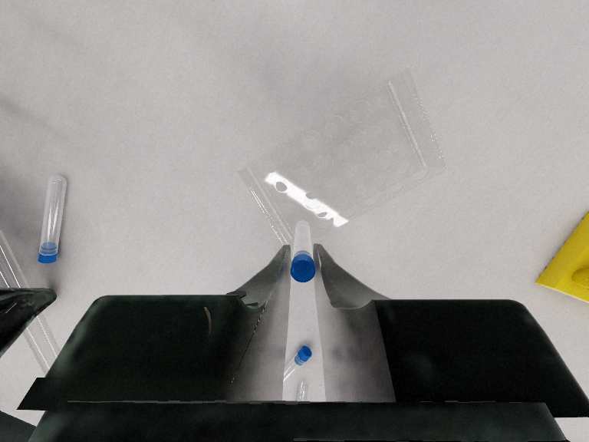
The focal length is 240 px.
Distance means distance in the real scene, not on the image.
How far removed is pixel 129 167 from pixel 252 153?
10.9 centimetres

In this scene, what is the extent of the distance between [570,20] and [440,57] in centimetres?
9.0

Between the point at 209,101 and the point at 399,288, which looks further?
the point at 399,288

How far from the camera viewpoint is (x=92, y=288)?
9.57 inches

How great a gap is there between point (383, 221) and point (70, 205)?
11.26 inches

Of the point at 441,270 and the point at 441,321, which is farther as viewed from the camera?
the point at 441,270

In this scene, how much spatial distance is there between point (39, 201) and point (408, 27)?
0.343 m

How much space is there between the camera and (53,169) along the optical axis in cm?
21.1

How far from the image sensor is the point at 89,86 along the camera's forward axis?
191 mm

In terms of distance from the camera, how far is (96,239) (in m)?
0.228

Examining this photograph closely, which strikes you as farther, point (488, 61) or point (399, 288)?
point (399, 288)

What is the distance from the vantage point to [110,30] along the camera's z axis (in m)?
0.180

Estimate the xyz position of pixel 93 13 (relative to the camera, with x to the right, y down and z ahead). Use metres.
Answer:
(-0.149, -0.154, 0.178)

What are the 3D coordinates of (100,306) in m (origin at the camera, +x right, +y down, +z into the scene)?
(-0.028, 0.012, 0.034)

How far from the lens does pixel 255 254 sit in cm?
22.7

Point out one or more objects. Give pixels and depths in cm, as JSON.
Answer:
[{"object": "clear well plate", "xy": [335, 168], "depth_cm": 16.8}, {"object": "blue capped test tube", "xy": [304, 245], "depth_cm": 14.2}]

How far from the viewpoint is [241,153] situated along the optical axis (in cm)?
20.2

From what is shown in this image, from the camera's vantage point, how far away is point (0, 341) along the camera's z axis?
19.5 cm
